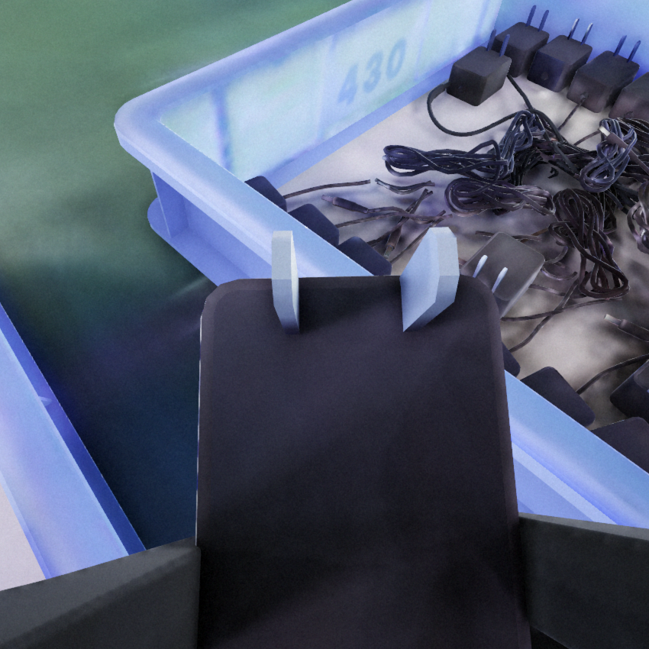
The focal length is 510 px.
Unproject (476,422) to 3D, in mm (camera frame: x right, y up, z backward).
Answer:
(16, -10, -54)

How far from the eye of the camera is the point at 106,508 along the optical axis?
8.95 inches

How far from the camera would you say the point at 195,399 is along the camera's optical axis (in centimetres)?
27.7

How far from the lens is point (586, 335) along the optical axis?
1.000 feet

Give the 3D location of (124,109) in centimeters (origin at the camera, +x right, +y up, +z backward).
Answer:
(-11.0, 11.9, -27.5)

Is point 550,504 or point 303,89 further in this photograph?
point 303,89

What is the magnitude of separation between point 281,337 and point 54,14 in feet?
2.03

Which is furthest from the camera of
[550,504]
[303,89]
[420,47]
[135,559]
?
[420,47]

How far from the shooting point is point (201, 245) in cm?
31.5

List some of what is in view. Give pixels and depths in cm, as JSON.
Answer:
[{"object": "black adapter", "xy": [564, 53], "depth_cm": 43.8}]

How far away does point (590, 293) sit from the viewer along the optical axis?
0.30m

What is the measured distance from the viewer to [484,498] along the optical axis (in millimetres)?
52

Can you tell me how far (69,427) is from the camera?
0.25 m

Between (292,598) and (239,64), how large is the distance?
31.9 cm

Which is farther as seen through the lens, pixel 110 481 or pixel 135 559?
pixel 110 481

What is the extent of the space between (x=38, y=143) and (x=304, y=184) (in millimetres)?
215

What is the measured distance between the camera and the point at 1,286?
12.32 inches

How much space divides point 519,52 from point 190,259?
1.142 ft
